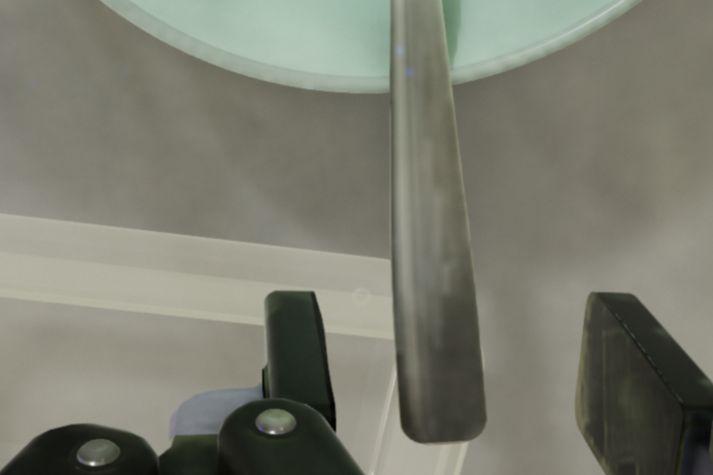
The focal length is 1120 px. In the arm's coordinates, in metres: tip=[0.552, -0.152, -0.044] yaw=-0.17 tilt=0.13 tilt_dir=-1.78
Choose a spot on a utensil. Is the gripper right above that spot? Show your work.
Utensil: at (437, 284)
Going straight down, the gripper lands at: (409, 230)
Gap right in the image: about 0.006 m
Gap up in the image: about -0.009 m
Image right, in the arm's axes = (cos(yaw), sin(yaw)) = (cos(-0.17), sin(-0.17)) = (0.986, -0.169)
Image up, in the arm's axes = (-sin(yaw), cos(yaw)) = (0.169, 0.986)
Move = gap right * image right + gap up * image up = 0.006 * (0.986, -0.169) + (-0.009) * (0.169, 0.986) = (0.004, -0.010) m
Goal = tip + move = (0.552, -0.152) + (0.004, -0.010) = (0.556, -0.162) m
Distance to move = sqrt(0.004^2 + (-0.010)^2) = 0.011 m
Lined up (within 0.02 m)? 0.011 < 0.02, so yes
